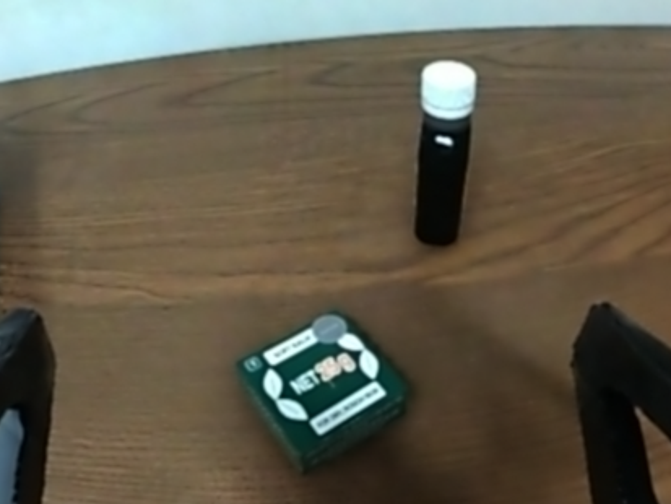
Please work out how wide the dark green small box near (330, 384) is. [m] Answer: 0.064 m
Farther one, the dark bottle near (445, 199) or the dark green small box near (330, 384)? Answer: The dark bottle
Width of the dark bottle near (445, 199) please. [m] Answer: 0.031 m
